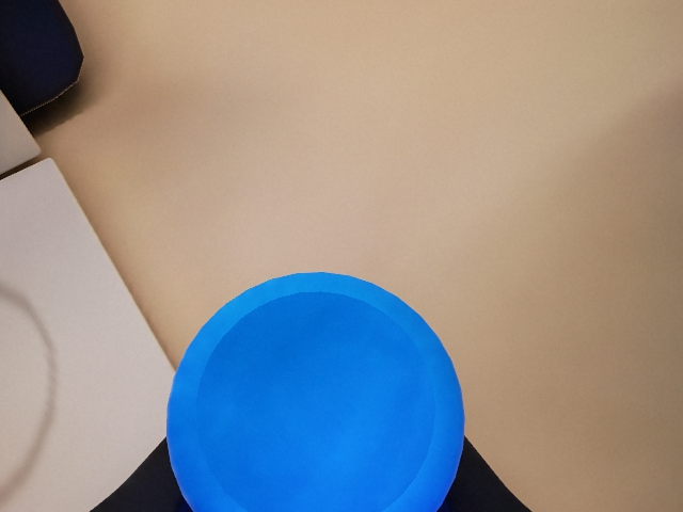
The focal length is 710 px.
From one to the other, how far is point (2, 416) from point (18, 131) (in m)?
0.062

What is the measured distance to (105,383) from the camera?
14.1 centimetres

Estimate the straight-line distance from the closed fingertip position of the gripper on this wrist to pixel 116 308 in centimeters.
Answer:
5.8

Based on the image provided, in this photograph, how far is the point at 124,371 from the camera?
14.2cm

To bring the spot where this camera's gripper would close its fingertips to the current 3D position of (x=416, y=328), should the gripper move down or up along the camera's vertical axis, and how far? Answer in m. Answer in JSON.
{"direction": "up", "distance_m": 0.019}

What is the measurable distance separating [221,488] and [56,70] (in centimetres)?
13.4

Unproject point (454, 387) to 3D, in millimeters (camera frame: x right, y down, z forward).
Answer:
(9, 10, 56)

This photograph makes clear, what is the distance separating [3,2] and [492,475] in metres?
0.137

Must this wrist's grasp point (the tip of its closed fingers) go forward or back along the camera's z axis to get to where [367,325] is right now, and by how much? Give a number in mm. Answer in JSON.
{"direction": "back", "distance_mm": 54}

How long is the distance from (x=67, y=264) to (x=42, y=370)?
2.3 centimetres

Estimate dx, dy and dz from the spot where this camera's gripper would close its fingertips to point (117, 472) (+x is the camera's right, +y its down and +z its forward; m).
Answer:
(-0.039, 0.017, 0.025)

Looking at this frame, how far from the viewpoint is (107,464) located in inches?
5.34

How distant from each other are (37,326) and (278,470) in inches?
4.29

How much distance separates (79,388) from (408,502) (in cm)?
10.6

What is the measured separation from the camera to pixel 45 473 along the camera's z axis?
135mm

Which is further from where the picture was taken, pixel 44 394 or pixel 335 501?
pixel 44 394

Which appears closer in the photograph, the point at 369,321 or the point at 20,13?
the point at 369,321

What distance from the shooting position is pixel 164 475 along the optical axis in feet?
0.252

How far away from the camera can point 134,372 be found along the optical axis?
142mm

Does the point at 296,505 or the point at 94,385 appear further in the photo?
the point at 94,385

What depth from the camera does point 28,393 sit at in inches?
5.52

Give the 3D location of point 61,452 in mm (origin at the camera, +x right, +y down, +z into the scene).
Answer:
(-54, 38, 136)

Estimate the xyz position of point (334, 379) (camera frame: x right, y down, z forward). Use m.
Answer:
(-0.001, 0.010, 0.055)

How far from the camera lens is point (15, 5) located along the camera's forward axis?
0.493 ft

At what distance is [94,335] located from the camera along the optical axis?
0.474 ft
